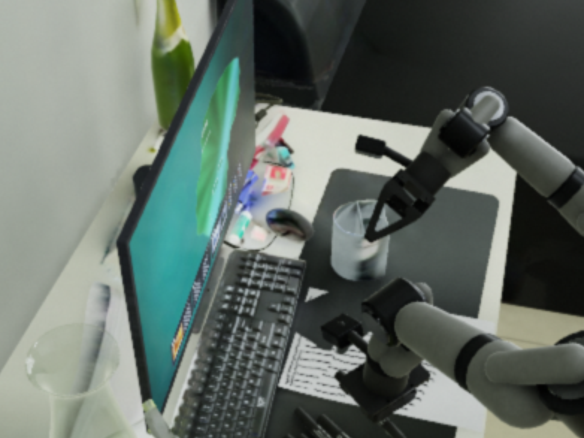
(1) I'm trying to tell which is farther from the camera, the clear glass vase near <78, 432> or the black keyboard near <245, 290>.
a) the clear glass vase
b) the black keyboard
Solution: b
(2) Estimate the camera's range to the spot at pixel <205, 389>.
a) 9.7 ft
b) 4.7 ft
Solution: b
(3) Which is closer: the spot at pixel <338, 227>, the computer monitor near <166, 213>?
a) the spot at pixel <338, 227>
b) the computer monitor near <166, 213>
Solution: b
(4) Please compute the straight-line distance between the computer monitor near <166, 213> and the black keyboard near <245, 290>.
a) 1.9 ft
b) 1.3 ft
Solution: b
